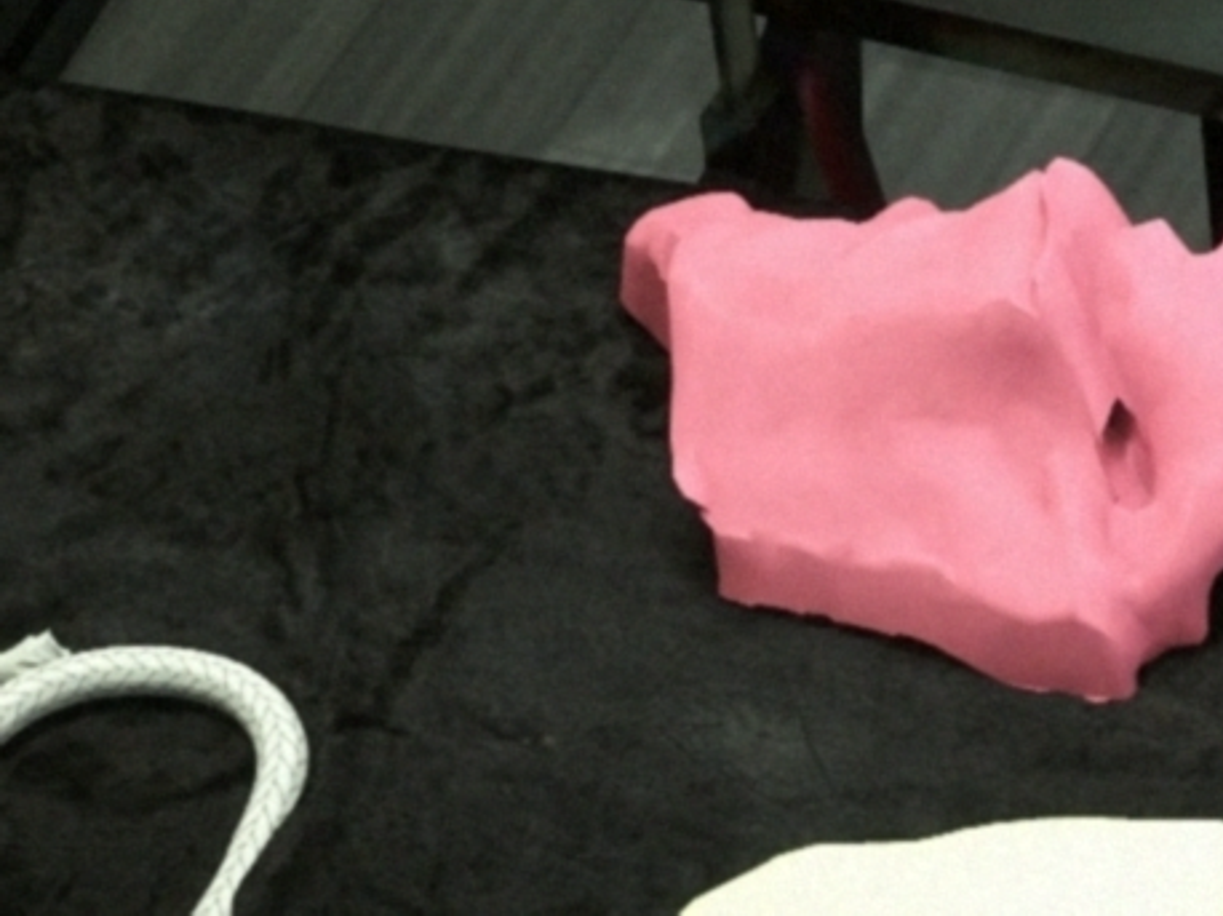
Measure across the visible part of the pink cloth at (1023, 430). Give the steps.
Physical span: about 13.8 cm
Endpoints: (1000, 192), (1050, 691)
Span in pixels = sqrt((1050 - 1000)^2 + (691 - 192)^2) = 501 px
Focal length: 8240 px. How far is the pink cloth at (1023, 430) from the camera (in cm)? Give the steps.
Distance = focal length * physical span / span in pixels = 8240 * 13.8 / 501 = 227.0 cm
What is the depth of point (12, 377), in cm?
239.6
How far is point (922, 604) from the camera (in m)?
2.260
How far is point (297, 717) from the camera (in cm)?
226.6
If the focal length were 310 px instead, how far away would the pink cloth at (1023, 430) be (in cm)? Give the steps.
Distance = focal length * physical span / span in pixels = 310 * 13.8 / 501 = 8.5 cm
